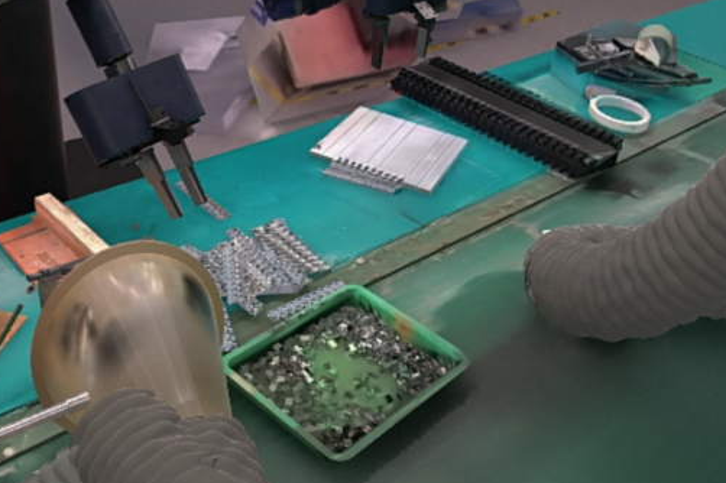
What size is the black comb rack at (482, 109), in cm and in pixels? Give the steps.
Actual size ≈ 39.1 cm
Opposite edges: (400, 71), (613, 166)
Size in pixels = √((613 - 400)² + (166 - 71)²) = 233 px
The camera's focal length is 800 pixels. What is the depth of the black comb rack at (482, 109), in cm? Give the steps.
Distance from the camera = focal length · actual size / size in pixels = 800 · 39.1 / 233 = 134.2 cm
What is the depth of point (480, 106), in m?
1.320
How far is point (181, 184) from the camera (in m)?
1.124
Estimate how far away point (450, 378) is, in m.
0.821
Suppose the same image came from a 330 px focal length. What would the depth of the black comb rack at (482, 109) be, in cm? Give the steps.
Distance from the camera = focal length · actual size / size in pixels = 330 · 39.1 / 233 = 55.4 cm
